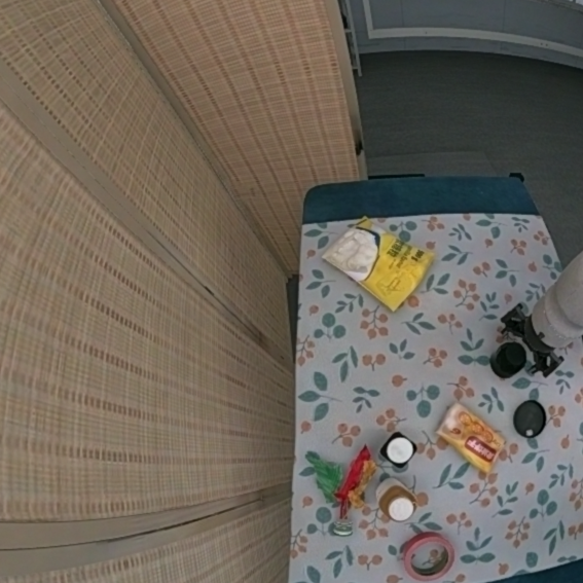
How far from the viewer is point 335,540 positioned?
0.504m

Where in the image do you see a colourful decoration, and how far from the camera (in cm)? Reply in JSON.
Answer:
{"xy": [329, 485], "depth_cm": 53.7}

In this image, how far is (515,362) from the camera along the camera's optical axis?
0.519 meters

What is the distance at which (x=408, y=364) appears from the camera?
2.113 feet

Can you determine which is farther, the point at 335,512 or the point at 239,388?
the point at 239,388

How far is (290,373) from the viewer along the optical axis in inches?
53.42

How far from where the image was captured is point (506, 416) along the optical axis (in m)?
0.530

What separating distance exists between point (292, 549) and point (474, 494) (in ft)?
1.310

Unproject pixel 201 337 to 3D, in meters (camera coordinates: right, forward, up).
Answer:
(-0.193, 0.652, -0.096)

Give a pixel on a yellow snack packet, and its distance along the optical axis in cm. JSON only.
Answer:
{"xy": [463, 425], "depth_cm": 53.4}

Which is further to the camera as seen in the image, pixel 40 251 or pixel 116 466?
pixel 116 466

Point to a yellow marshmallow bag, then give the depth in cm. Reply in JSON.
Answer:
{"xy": [394, 283], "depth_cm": 68.7}

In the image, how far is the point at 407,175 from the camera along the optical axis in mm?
1685

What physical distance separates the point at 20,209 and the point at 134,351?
260 mm

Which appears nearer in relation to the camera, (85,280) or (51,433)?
(51,433)

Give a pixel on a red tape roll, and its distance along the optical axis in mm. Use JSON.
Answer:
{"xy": [427, 574], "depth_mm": 397}

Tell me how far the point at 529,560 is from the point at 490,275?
0.687 m

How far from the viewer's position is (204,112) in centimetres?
79.7

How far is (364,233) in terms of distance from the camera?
2.507 ft

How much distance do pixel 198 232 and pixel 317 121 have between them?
44.9 centimetres

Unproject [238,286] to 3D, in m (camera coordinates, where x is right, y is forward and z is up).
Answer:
(-0.164, 0.967, 0.017)

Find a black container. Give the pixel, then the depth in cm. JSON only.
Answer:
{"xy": [510, 351], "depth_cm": 53.3}
